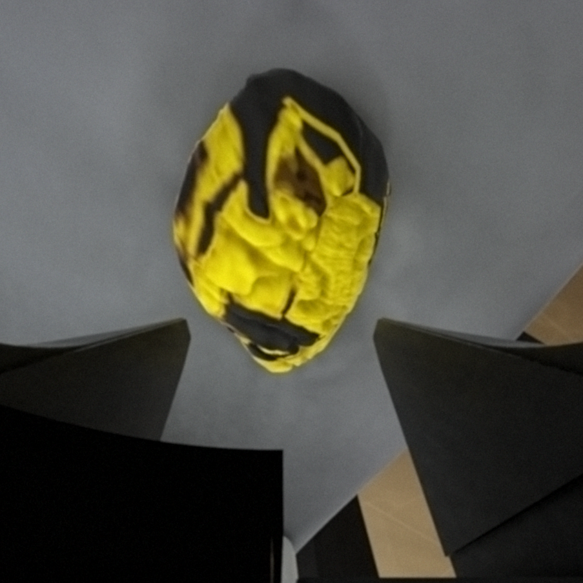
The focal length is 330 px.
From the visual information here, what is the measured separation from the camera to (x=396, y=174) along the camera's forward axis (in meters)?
0.258

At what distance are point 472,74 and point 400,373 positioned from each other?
9.54 inches

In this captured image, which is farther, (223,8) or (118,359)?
(223,8)

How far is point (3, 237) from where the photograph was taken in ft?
0.839

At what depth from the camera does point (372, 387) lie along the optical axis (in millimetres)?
319

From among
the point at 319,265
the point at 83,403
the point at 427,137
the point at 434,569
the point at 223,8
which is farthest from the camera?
the point at 434,569

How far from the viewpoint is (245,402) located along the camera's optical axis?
0.317 metres

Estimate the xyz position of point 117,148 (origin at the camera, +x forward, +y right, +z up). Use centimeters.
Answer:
(24.0, -13.0, 10.6)

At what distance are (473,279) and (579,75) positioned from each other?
0.525 feet

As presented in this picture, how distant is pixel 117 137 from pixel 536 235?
33.8cm

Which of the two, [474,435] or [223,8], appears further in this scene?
[223,8]

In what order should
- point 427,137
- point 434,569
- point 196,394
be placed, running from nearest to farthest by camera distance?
1. point 427,137
2. point 196,394
3. point 434,569

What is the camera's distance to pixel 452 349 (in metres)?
0.077

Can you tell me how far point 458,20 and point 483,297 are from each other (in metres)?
0.208

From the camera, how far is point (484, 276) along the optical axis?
0.289 metres

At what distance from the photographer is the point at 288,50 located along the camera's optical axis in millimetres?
227

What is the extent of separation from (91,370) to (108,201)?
0.230 m

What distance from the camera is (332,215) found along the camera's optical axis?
183mm

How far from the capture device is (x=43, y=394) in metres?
0.052

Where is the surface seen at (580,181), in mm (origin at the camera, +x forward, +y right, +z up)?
(267, 226, 86)

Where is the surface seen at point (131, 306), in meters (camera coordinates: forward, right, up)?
(0.280, -0.138, -0.013)

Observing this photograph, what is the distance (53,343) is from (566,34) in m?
0.347

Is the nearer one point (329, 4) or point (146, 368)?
point (146, 368)
